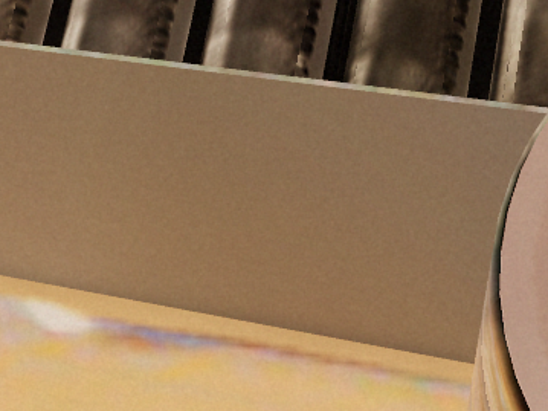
Would you say point (161, 42) is behind point (361, 126), depth-wise, from the camera's view?
yep
How far is point (386, 303) from me, looking through this camera? Tell me briefly.
35.8 cm, roughly.
Tell me the distance from the camera to point (257, 291). Answer in a sentence.
I'd estimate 36.6 cm.
